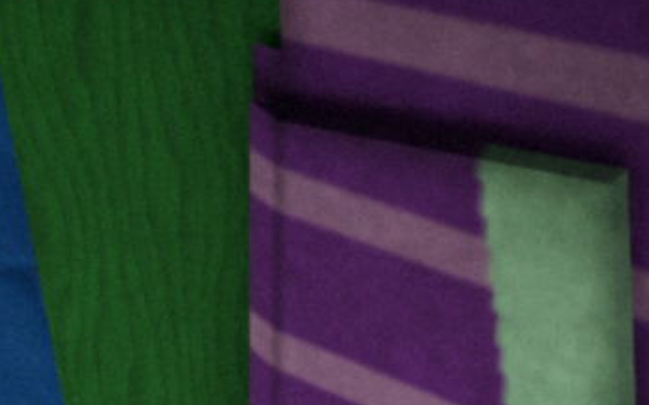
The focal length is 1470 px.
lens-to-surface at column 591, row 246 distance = 17.1 cm.
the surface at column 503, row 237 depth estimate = 17.8 cm.
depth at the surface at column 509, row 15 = 16.9 cm.
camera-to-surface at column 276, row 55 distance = 19.3 cm.
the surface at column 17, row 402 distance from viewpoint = 41.3 cm.
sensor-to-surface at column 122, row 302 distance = 23.7 cm.
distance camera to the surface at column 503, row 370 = 18.6 cm.
